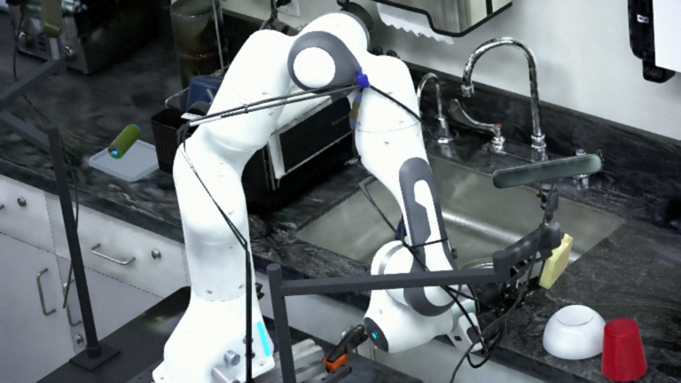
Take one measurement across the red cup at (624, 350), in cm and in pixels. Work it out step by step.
True size ≈ 6.8 cm
Endpoints: (602, 350), (643, 350)
Size in the image = 643 - 602 = 41 px
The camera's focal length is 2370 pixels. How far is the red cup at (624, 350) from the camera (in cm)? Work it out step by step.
Depth = focal length * true size / size in the image = 2370 * 6.8 / 41 = 393.1 cm
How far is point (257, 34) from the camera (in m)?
3.88
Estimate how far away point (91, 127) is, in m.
5.01
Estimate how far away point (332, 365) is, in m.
4.17
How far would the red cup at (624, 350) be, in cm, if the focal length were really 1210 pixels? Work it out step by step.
Depth = focal length * true size / size in the image = 1210 * 6.8 / 41 = 200.7 cm
